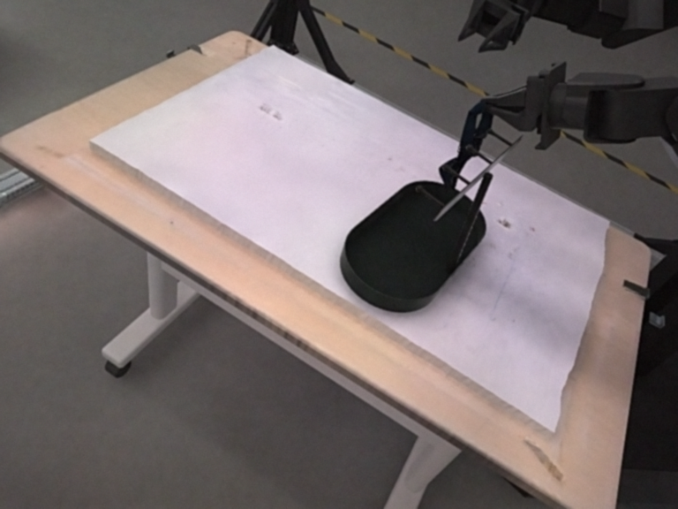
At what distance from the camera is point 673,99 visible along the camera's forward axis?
600 millimetres

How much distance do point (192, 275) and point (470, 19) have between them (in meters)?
0.64

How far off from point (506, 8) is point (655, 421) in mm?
973

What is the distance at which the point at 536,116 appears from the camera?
682 mm

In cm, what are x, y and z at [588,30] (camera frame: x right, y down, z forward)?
(51.4, -46.1, 108.4)

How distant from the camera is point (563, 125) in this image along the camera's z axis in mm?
672

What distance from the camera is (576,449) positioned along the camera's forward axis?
68.1 cm

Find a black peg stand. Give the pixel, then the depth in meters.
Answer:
(425, 247), 0.829 meters

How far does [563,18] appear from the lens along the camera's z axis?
1.05 meters

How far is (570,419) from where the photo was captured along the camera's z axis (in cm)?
71.0

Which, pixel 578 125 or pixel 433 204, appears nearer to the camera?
pixel 578 125

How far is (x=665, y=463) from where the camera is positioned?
3.761 feet

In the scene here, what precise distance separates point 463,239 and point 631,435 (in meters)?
0.77

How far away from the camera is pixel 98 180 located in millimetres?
798

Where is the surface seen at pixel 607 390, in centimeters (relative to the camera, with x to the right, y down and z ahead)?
(38.7, 19.5, 75.8)

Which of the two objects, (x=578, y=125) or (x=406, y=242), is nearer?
(x=578, y=125)

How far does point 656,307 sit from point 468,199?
0.67 m

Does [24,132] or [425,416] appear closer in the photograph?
[425,416]
